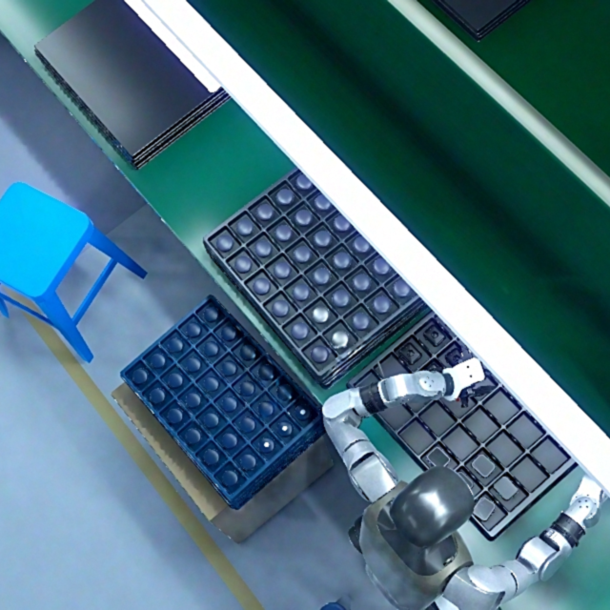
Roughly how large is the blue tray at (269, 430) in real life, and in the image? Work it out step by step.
Physical span ≈ 46.1 cm
Opposite edges: (165, 332), (284, 468)
Apparent span = sqrt((284 - 165)^2 + (468 - 332)^2) = 181 px
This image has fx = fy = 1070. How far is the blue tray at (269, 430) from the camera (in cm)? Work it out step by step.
Distance = focal length * physical span / apparent span = 1070 * 46.1 / 181 = 272.5 cm
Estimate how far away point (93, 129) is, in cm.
271.9
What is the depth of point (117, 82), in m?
2.677
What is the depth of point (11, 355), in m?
3.349
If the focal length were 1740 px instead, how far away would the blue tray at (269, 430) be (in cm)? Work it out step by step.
Distance = focal length * physical span / apparent span = 1740 * 46.1 / 181 = 443.2 cm
